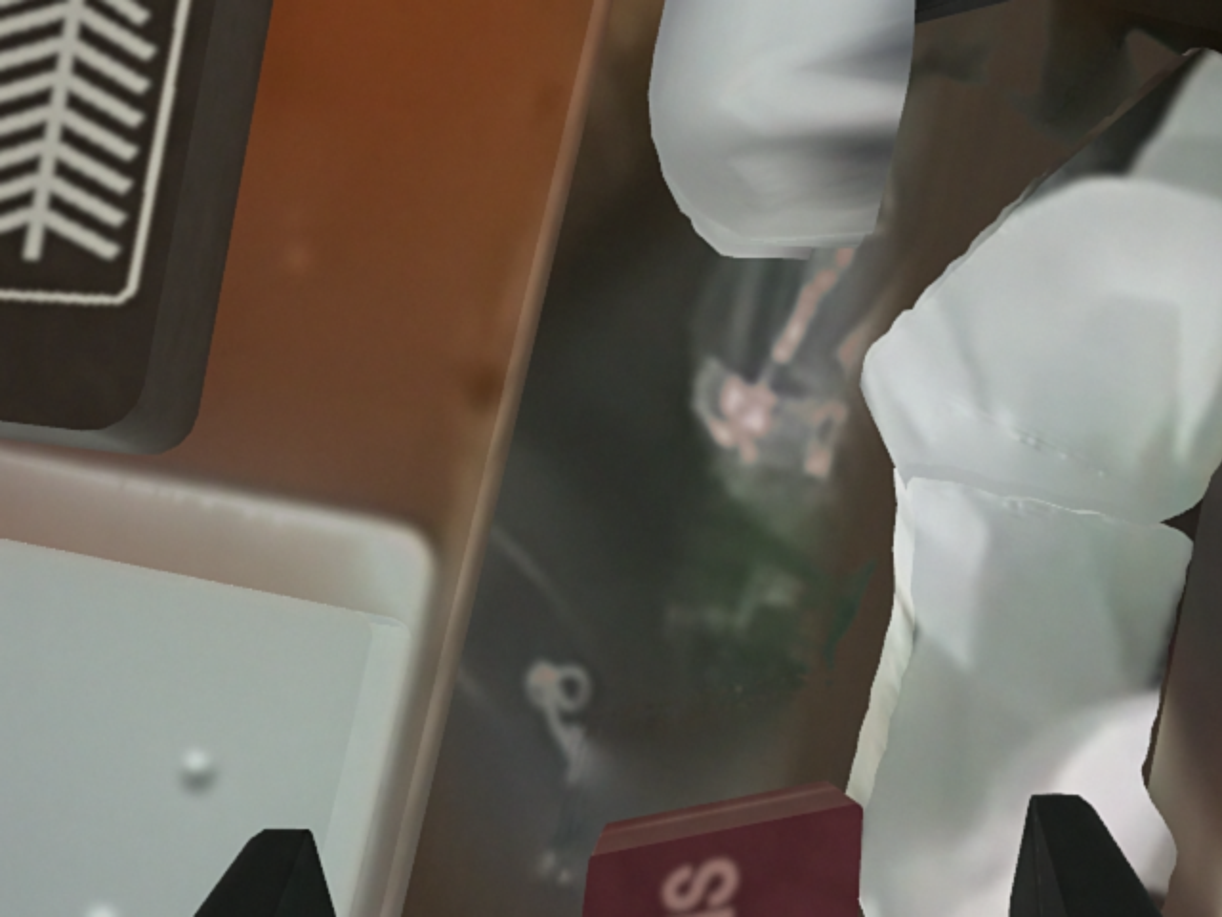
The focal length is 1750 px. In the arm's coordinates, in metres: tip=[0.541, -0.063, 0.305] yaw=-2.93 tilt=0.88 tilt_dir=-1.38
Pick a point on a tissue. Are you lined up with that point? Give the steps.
Tissue: at (1104, 283)
Spot straight below the gripper: (674, 734)
Error right in the picture ≈ 0.074 m
Error up in the picture ≈ 0.079 m
Picture right, in the arm's axes = (cos(yaw), sin(yaw)) = (cos(-2.93), sin(-2.93)) = (-0.978, -0.210)
Picture up, in the arm's axes = (-sin(yaw), cos(yaw)) = (0.210, -0.978)
Move = error right · picture right + error up · picture up = 0.074 · (-0.978, -0.210) + 0.079 · (0.210, -0.978) = (-0.056, -0.093) m
Target = tip + move = (0.541, -0.063) + (-0.056, -0.093) = (0.485, -0.156) m
Length of the move = √((-0.056)² + (-0.093)²) = 0.109 m
Lined up (within 0.02 m)? 0.109 ≥ 0.02, so no
